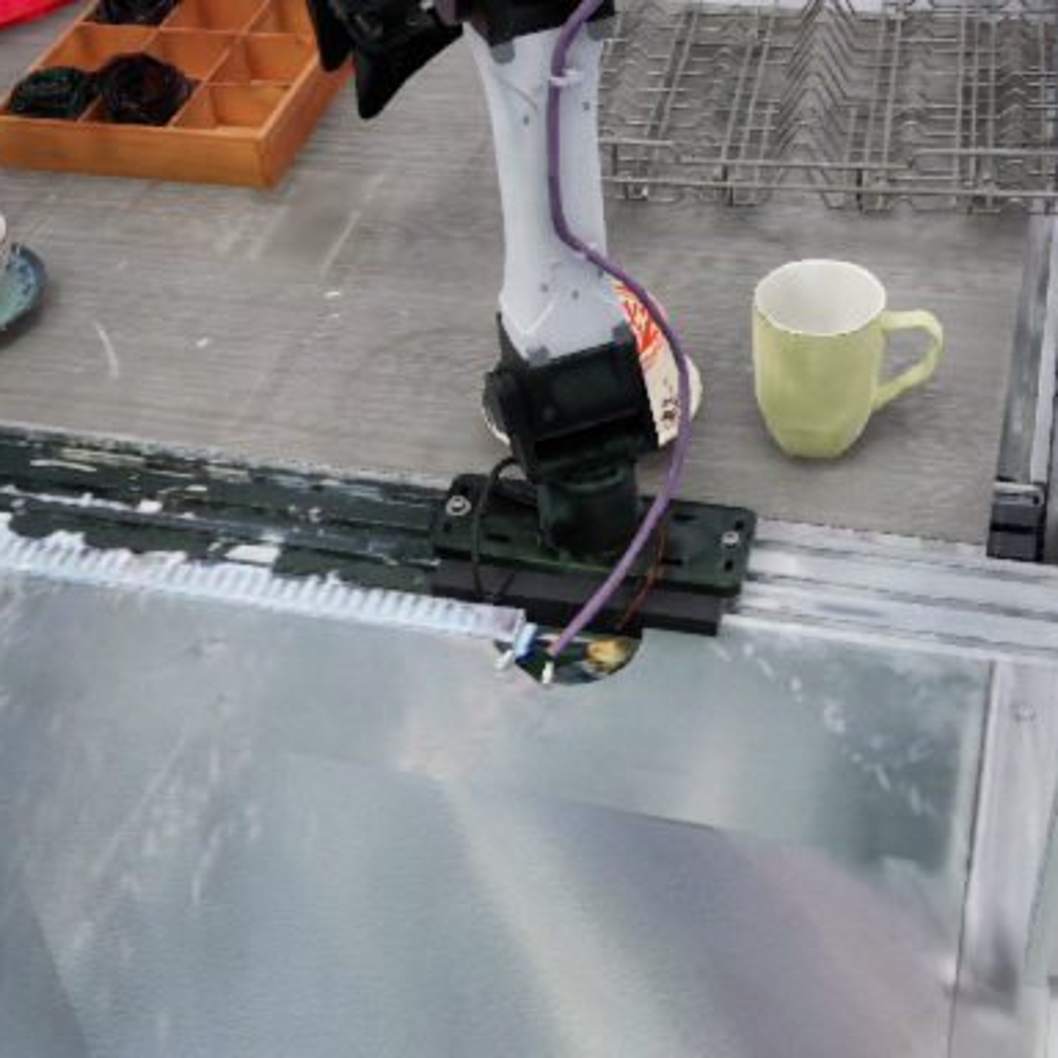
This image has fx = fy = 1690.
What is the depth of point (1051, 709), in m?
0.957
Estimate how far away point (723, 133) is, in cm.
144.3
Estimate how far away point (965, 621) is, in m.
1.013
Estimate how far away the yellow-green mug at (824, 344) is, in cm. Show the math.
Physical size ≈ 11.5 cm
Opposite edges: (765, 276), (879, 407)
Size in the image = √((879 - 765)² + (407 - 276)²) = 174 px
Distance from the camera = focal length × physical size / size in the image = 1690 × 11.5 / 174 = 111.7 cm
